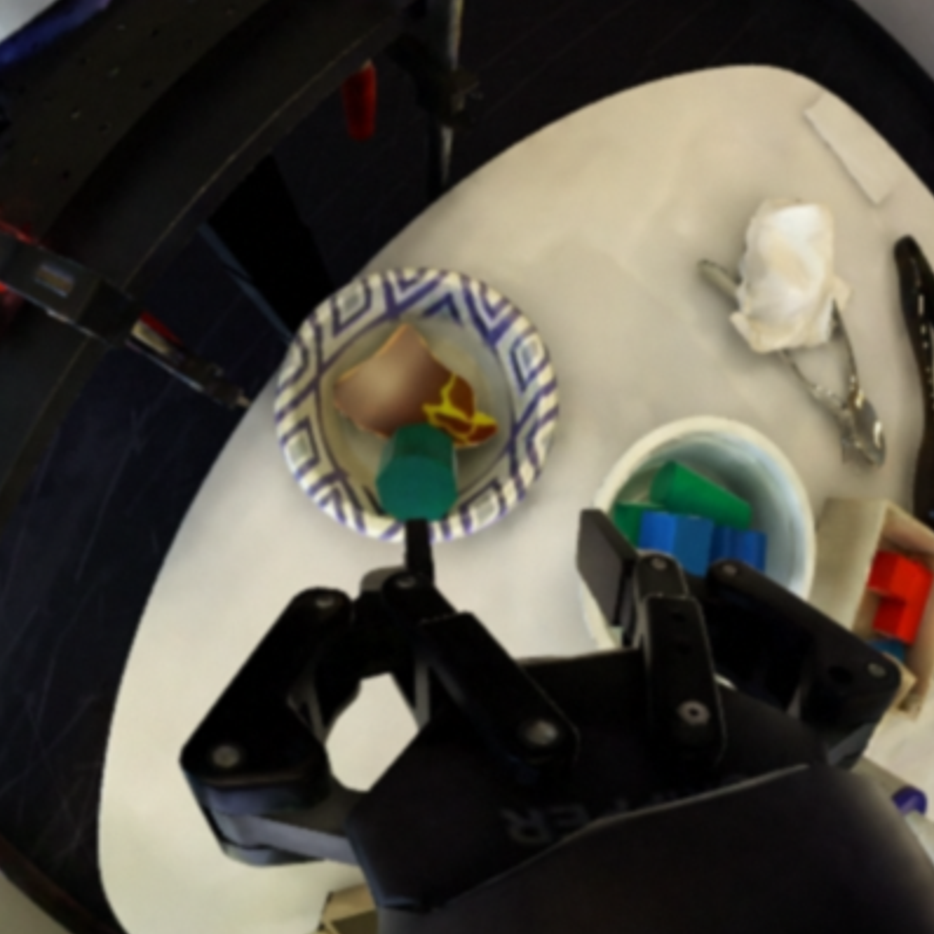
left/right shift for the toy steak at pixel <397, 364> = 3.2 cm to the left
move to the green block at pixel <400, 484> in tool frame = 3.1 cm to the left, then 1.9 cm down, then 9.4 cm forward
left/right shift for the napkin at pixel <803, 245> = 24.2 cm to the right
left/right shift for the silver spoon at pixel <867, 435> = 32.5 cm to the right
